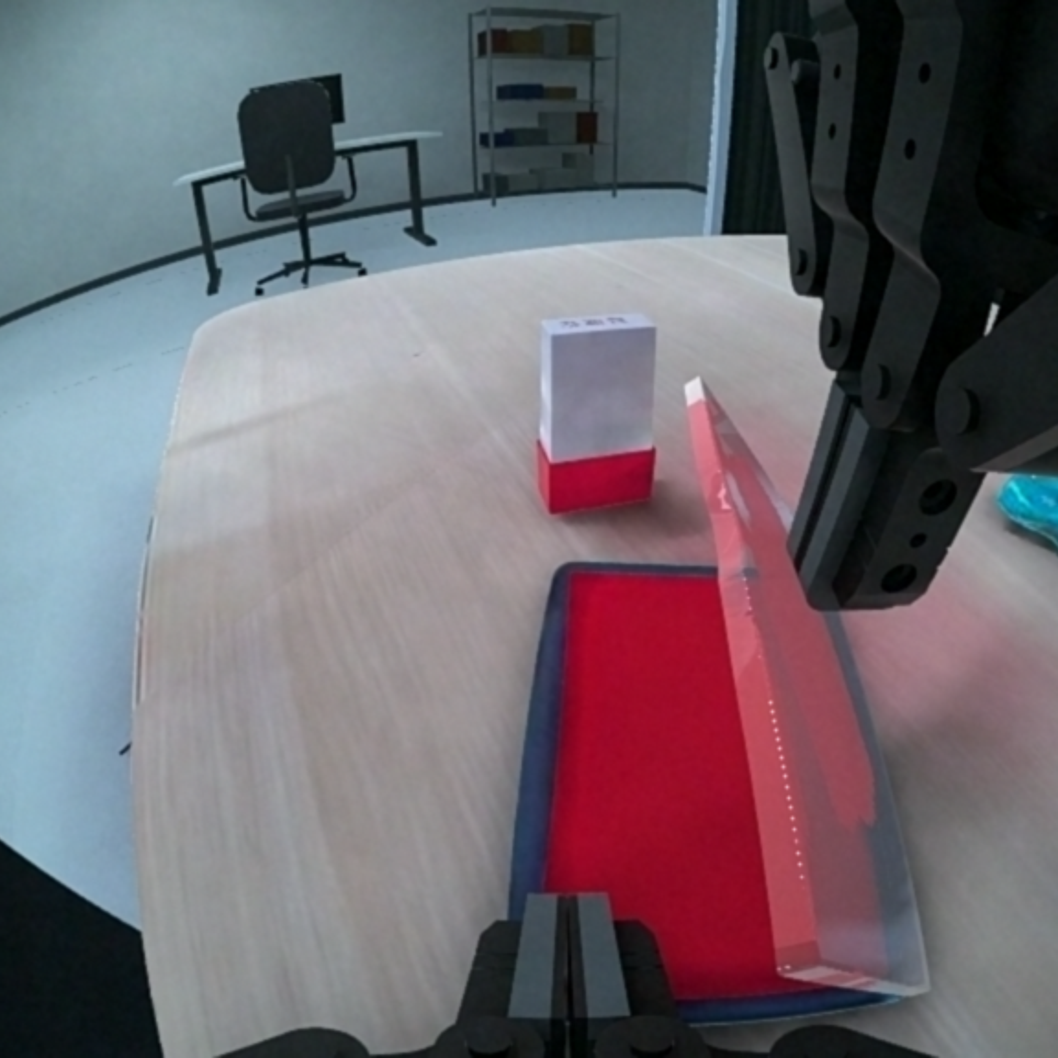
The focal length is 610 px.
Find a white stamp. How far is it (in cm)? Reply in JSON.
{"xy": [596, 427], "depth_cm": 19.6}
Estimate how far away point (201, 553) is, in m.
0.195
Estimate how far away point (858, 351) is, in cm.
7.9
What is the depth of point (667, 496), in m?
0.220
